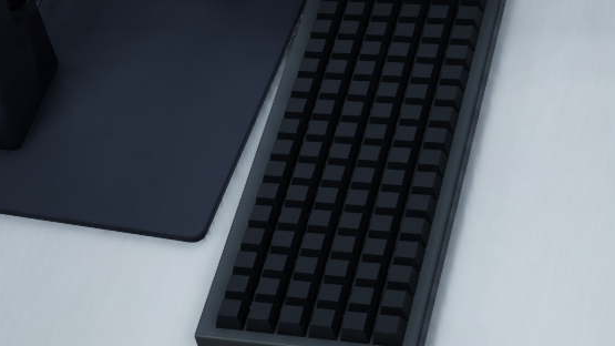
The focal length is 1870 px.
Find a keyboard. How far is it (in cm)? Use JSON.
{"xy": [398, 113], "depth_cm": 125.1}
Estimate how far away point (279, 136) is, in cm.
125.5
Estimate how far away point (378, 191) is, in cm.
120.8
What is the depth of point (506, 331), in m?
1.13
